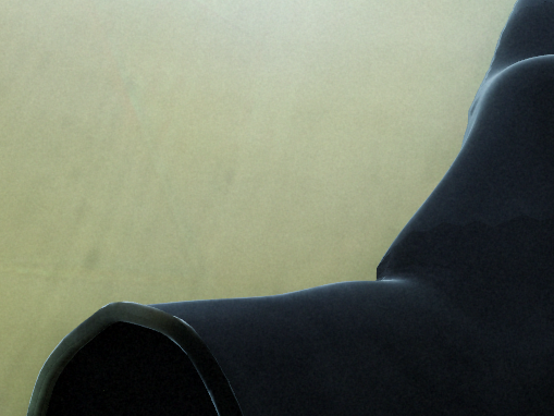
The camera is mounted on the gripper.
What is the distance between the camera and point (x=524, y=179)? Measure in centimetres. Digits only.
19.8

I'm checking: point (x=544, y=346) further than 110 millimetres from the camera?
Yes

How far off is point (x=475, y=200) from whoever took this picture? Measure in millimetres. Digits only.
199

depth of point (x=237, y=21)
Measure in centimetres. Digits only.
31.3

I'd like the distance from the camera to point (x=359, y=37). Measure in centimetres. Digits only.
30.9

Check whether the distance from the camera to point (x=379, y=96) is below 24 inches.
Yes

